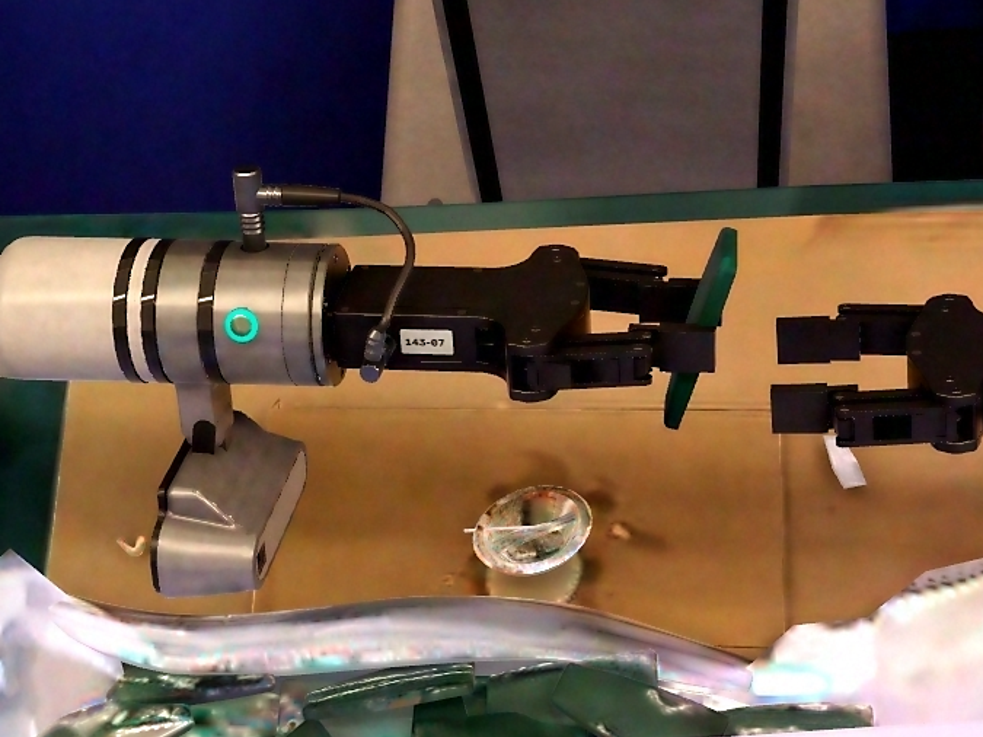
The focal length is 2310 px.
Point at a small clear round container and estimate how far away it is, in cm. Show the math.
Pixel: (548, 536)
Opposite edges: (479, 559), (586, 502)
Span in pixels = √((586 − 479)² + (559 − 502)²) = 121 px
True span ≈ 5.7 cm
Distance = focal length × true span / span in pixels = 2310 × 5.7 / 121 = 108.8 cm
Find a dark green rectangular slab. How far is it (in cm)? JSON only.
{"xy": [705, 300], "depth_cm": 87.7}
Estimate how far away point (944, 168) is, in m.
2.107
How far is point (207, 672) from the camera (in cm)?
106.5
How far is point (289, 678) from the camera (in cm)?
108.5
